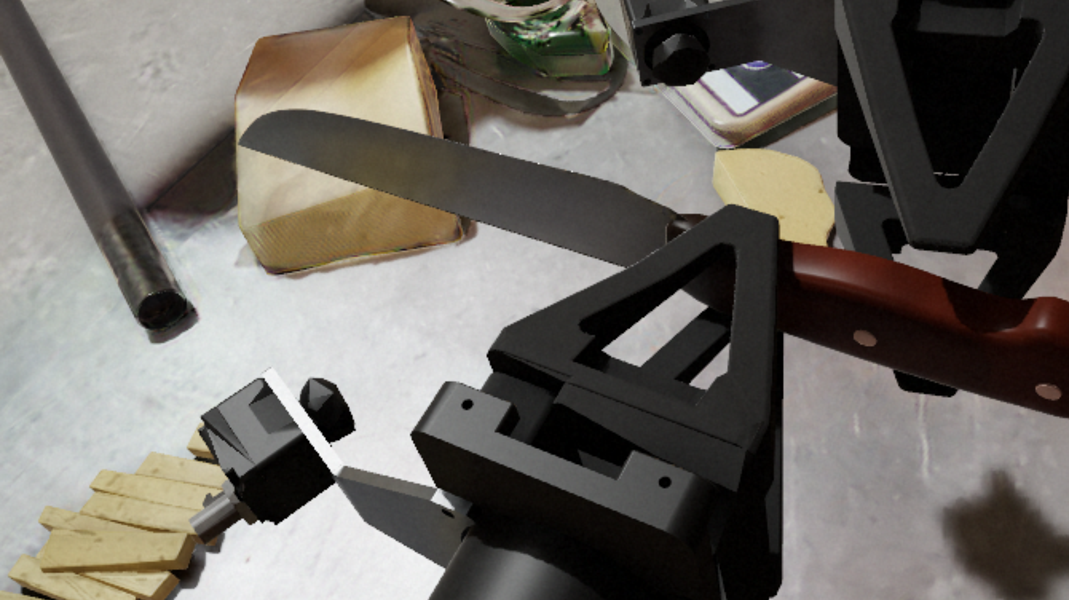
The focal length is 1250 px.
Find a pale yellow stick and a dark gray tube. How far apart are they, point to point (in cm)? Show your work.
Pale yellow stick: pixel (125, 551), depth ≈ 52.4 cm
Dark gray tube: pixel (125, 256), depth ≈ 61.8 cm
Difference across the image ≈ 12.6 cm
Depth difference = 61.8 − 52.4 = 9.4 cm
Distance = √(difference across the image² + depth difference²) = √(12.6² + 9.4²) = 15.7 cm
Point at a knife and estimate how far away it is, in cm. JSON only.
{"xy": [1009, 353], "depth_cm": 29.4}
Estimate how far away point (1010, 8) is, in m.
0.313
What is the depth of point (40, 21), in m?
0.792
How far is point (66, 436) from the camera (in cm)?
58.4
